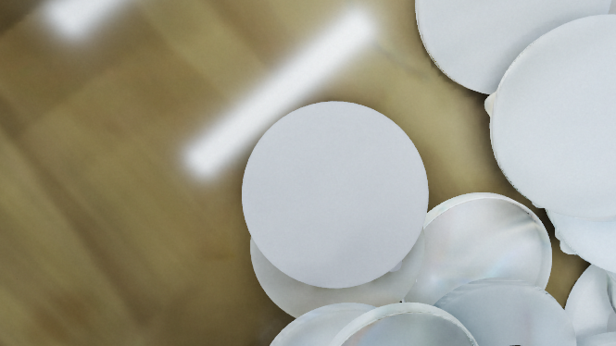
Input: How wide do my fingers need to spread to hold the white lid at pixel (x=340, y=185)?
Output: 5.4 centimeters
Input: Can you tell how far the white lid at pixel (x=340, y=185) is from the camera?
Output: 14.4 centimeters
